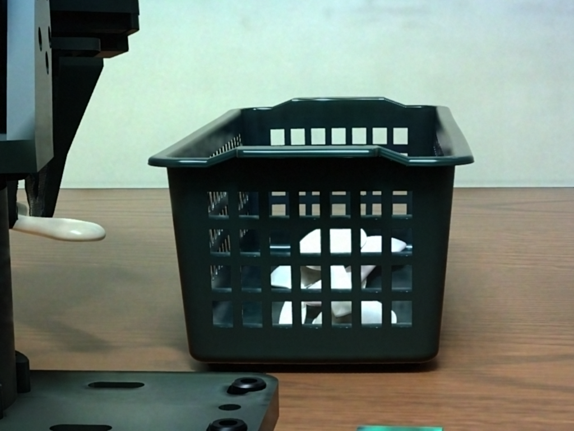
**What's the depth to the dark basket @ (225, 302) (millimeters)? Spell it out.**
Six hundred sixty-six millimetres.

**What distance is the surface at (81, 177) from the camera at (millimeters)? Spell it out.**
One thousand one hundred fifty-nine millimetres.

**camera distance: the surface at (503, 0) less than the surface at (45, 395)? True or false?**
False.

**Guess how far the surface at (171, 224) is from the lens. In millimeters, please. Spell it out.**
Nine hundred fifty-seven millimetres.

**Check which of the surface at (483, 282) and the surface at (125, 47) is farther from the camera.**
The surface at (483, 282).

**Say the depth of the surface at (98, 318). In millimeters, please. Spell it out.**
Six hundred sixty-five millimetres.

